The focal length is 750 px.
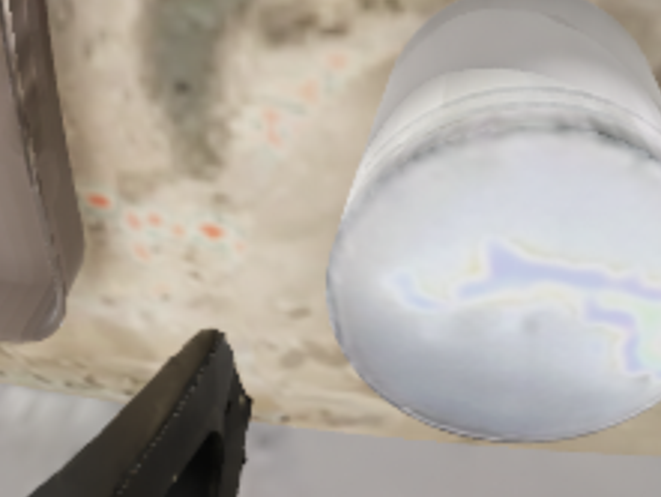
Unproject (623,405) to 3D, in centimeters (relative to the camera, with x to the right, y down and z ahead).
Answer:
(4.5, 2.4, 10.6)

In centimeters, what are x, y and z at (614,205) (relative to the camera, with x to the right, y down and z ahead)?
(3.4, -0.5, 8.5)

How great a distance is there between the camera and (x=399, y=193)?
91 mm

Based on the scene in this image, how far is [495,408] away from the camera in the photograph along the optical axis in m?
0.11

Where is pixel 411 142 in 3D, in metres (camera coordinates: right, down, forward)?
(0.010, -0.013, 0.093)

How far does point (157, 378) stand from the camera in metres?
0.10

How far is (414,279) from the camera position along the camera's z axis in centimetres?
9.7

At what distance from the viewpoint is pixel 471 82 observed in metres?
0.10

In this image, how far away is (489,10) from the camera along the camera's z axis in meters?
0.12

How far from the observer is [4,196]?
0.609 feet

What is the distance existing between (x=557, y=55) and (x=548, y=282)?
3.4 centimetres

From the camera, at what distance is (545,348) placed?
0.10m

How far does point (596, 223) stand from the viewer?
0.284 feet

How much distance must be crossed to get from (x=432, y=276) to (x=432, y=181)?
0.01 meters

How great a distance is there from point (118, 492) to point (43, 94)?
0.349 feet
